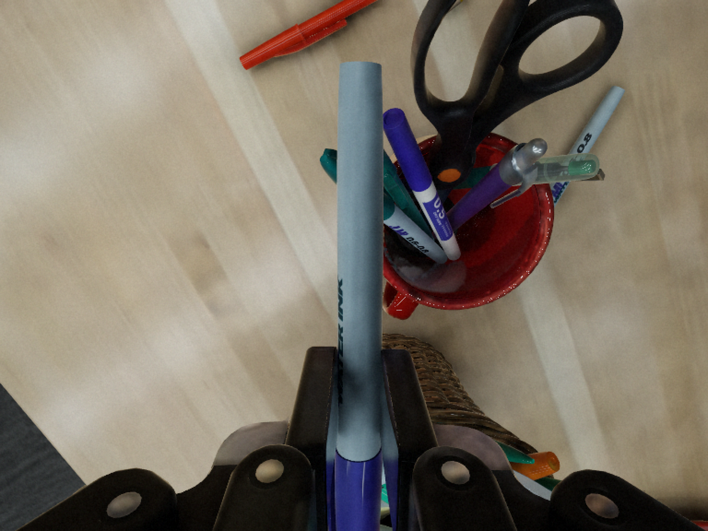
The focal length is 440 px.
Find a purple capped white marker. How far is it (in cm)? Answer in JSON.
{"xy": [362, 206], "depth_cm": 9.0}
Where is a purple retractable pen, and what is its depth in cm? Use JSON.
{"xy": [477, 198], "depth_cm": 21.1}
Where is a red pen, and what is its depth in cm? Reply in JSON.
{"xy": [313, 26], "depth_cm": 25.2}
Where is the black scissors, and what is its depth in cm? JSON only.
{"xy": [454, 160], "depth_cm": 20.0}
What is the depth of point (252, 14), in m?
0.26
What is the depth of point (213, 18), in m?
0.26
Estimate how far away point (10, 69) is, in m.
0.27
